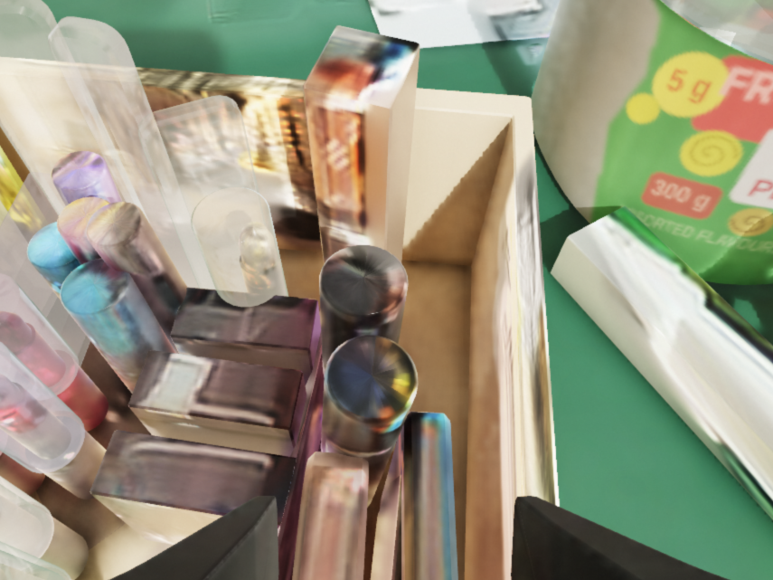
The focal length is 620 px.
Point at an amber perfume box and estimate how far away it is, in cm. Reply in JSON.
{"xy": [377, 124], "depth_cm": 14.7}
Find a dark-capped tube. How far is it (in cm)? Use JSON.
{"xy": [383, 387], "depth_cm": 12.0}
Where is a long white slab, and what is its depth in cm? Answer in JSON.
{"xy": [753, 415], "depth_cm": 20.0}
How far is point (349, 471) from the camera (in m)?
0.131
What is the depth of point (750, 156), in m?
0.204
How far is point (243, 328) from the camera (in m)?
0.182
